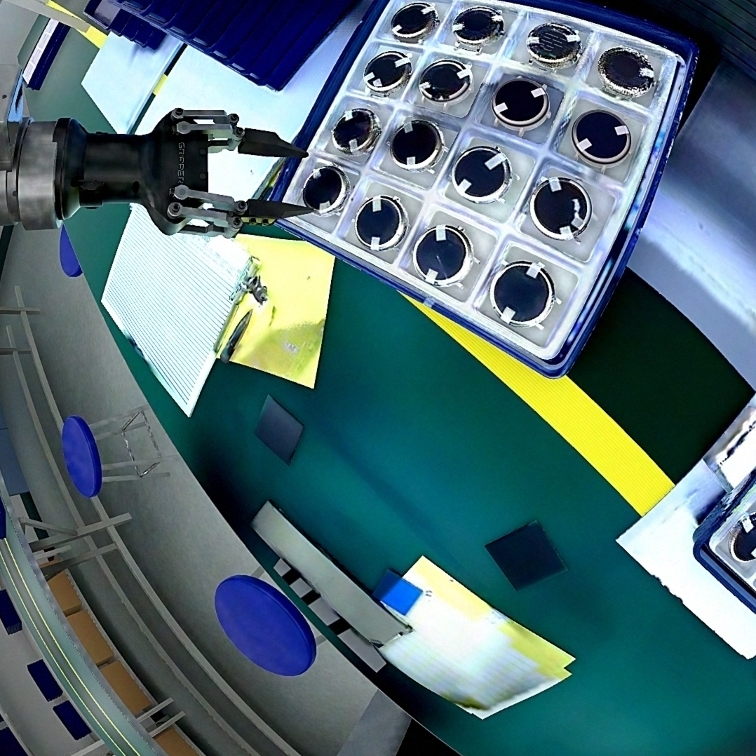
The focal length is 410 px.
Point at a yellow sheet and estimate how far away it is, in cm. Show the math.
Position in the image: (272, 339)
Edges: (264, 371), (285, 239)
Apparent size = sqrt((285 - 264)**2 + (371 - 239)**2) = 134 px
Real size ~ 14.1 cm
Depth = focal length * real size / apparent size = 410 * 14.1 / 134 = 43.1 cm
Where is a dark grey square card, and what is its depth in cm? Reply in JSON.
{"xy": [269, 421], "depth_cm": 42.8}
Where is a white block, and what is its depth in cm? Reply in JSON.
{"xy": [755, 429], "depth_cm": 20.1}
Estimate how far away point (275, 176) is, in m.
0.423
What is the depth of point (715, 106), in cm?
22.3
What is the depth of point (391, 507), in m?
0.366
